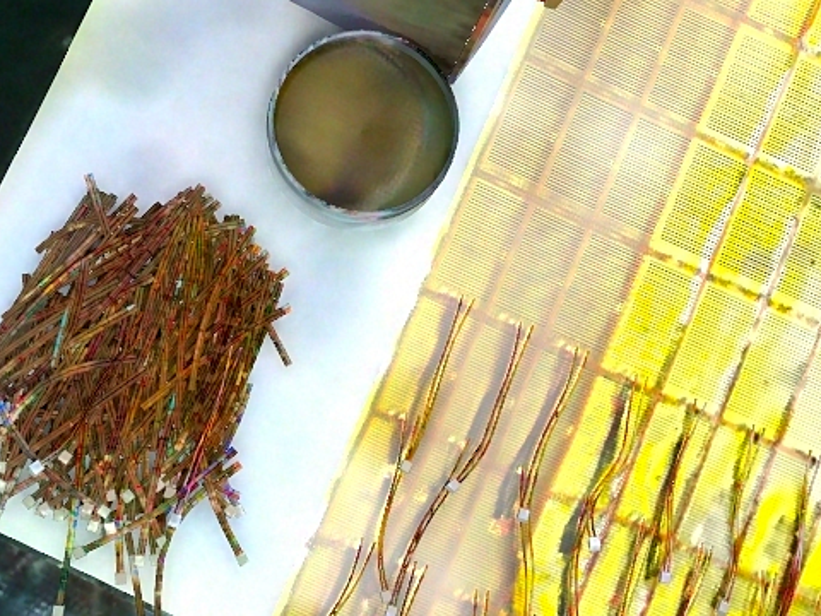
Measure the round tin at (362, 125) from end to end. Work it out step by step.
Physical size ≈ 7.4 cm
Opposite edges: (362, 30), (362, 231)
Size in pixels = 231 − 30 = 201 px
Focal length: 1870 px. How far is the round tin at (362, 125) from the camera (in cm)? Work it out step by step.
Depth = focal length × physical size ÷ size in pixels = 1870 × 7.4 ÷ 201 = 68.8 cm
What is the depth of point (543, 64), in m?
0.72
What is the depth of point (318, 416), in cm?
69.2
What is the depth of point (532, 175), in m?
0.71
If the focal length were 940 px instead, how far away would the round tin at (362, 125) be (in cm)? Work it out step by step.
Depth = focal length × physical size ÷ size in pixels = 940 × 7.4 ÷ 201 = 34.6 cm
